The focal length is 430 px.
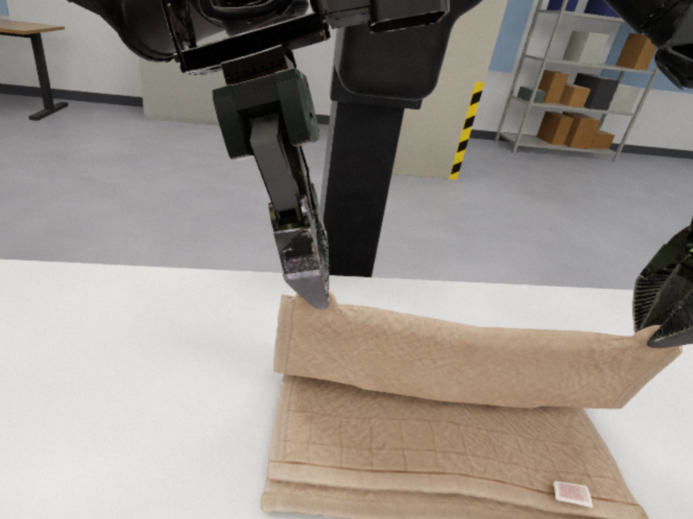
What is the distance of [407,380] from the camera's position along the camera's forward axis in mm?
409

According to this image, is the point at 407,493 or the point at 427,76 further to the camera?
the point at 427,76

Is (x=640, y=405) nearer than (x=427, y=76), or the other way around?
(x=640, y=405)

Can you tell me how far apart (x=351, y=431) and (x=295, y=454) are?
0.197ft

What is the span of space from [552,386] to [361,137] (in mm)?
694

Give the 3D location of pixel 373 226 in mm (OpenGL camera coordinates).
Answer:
(63, 82, -1081)

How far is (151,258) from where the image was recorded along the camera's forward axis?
6.691 feet

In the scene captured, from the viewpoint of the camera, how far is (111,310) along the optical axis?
0.534 meters

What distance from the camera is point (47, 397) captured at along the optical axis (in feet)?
1.337

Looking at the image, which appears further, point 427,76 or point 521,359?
point 427,76

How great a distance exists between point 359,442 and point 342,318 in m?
0.136

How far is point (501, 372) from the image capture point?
1.305 feet

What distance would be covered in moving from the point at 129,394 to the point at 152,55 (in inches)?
14.53

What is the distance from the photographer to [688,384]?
1.895 feet

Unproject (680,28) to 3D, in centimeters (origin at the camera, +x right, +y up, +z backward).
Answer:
(21.9, 15.2, -29.9)

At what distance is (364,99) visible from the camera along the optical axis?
2.881ft

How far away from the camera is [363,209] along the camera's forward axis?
1056mm
